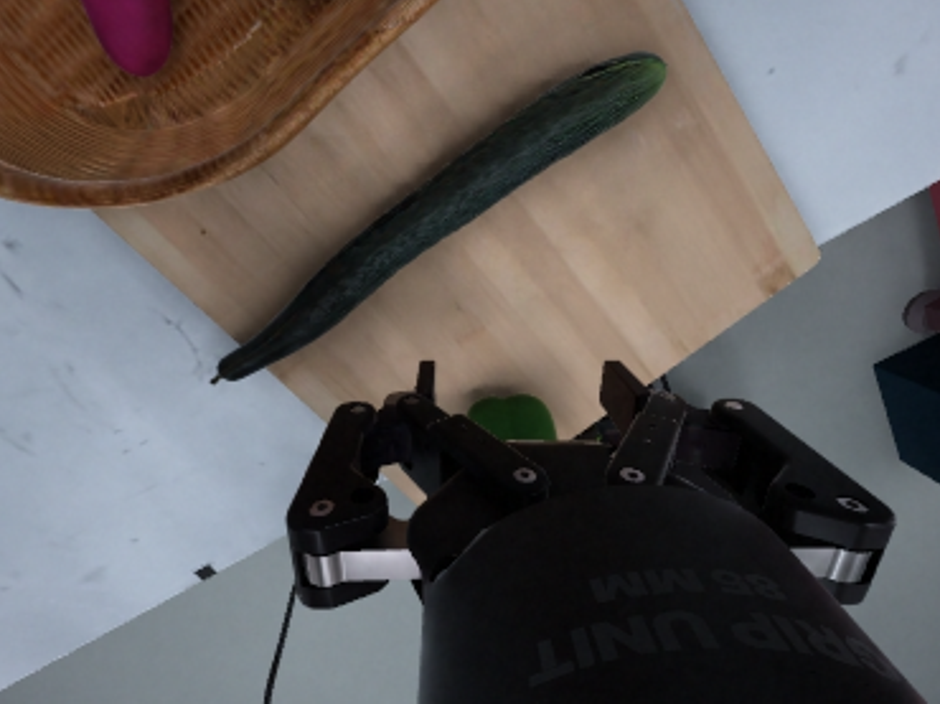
**how much do i slide the jaws over and up or down so they're lined up on the dark green cucumber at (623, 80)
(Unit: centimeters) Leave out the unit. Use signs: + is right and down.**
6.1, -13.7

**how much do i slide the jaws over and up or down so they're lined up on the surface at (527, 36)
(Unit: centimeters) Leave out the unit. Use signs: + is right and down.**
1.2, -16.5

**how much do i slide the jaws over and up or down so they're lined up on the surface at (52, 1)
(Unit: centimeters) Leave out the unit. Positive means right and down.**
-25.1, -17.8

**how much do i slide the jaws over and up or down so they're lined up on the surface at (562, 13)
(Unit: centimeters) Leave out the unit. Count right and down as positive.**
3.3, -17.7

